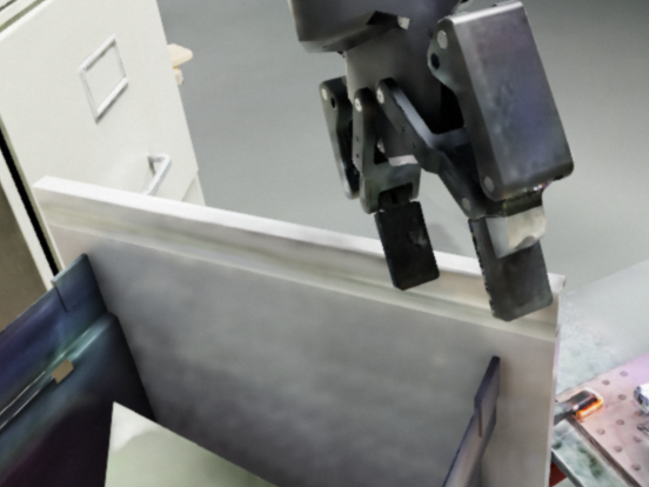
From the look of it, pixel (44, 434) is 53.8 centimetres from the camera.
From the look of it, pixel (644, 401) is 77.9 centimetres from the camera.
From the look of it, pixel (115, 134) is 73.9 centimetres from the camera.
From the look of it, pixel (477, 159) is 23.0 centimetres from the camera.
